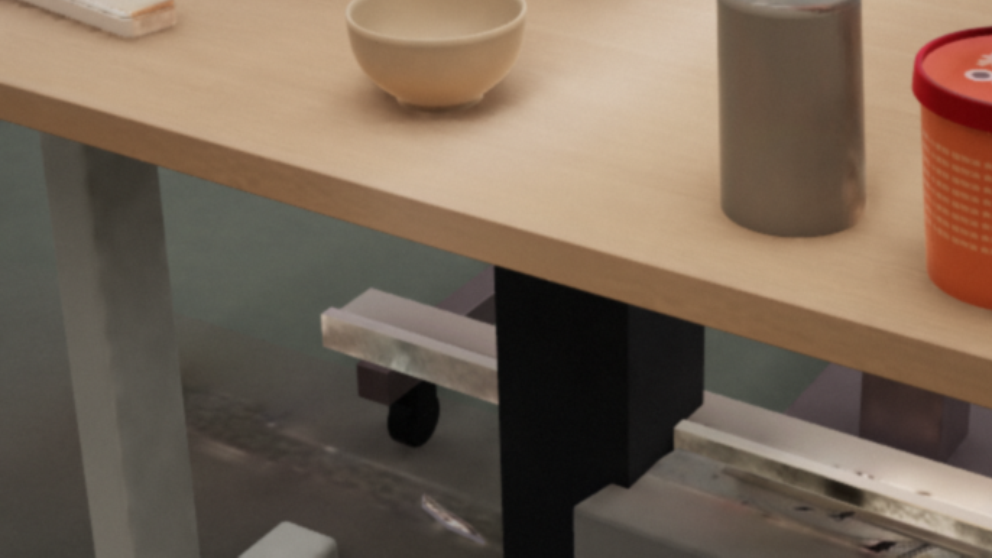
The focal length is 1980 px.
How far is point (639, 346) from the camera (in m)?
1.748
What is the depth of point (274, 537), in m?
1.935
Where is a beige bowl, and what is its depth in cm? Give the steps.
Position in the image: (415, 44)
Edge pixels: (349, 45), (522, 45)
Apparent size = 522 − 349 = 173 px
True size ≈ 9.3 cm
Depth = focal length × true size ÷ apparent size = 1980 × 9.3 ÷ 173 = 106.4 cm
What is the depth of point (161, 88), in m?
1.133
